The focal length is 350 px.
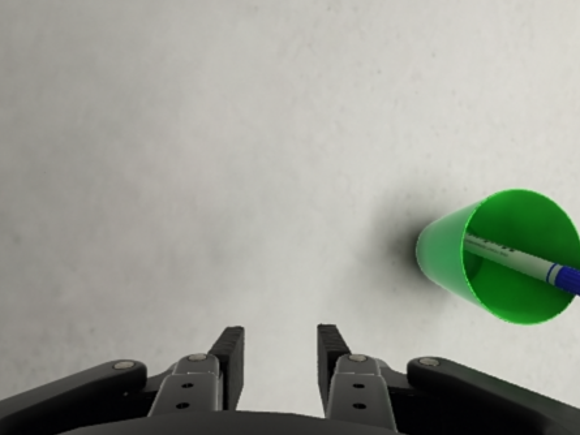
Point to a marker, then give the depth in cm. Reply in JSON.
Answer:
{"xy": [503, 258], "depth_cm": 22.7}

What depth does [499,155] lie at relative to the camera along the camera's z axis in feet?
0.96

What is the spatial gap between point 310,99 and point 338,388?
24.1cm

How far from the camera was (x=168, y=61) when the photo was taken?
26.2 cm

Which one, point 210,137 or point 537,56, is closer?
point 210,137

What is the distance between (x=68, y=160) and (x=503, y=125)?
346 mm

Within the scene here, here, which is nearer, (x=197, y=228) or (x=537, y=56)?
(x=197, y=228)

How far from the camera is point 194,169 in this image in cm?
25.9

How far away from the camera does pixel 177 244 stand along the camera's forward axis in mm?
254

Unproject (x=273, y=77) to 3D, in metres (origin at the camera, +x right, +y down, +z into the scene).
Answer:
(-0.014, -0.112, 0.272)

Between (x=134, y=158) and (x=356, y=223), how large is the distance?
0.568 feet

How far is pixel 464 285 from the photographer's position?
0.20m

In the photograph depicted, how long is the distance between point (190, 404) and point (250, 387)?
208 millimetres

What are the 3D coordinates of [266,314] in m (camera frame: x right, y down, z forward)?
(-0.018, 0.070, 0.258)

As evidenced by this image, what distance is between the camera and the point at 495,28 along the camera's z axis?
301 mm

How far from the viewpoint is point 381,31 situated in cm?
28.7

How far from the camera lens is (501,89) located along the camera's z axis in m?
0.30
